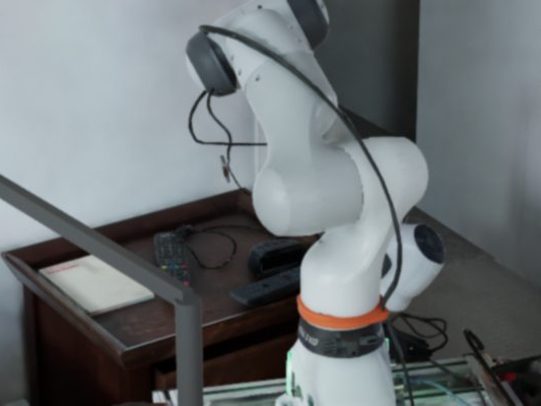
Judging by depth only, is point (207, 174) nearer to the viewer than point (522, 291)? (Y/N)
Y.

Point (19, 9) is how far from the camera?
3.17 m.

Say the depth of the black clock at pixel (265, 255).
3.24 m.

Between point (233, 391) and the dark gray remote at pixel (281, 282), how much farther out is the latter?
0.47 m.

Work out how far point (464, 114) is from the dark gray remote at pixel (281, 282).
1.67 m.

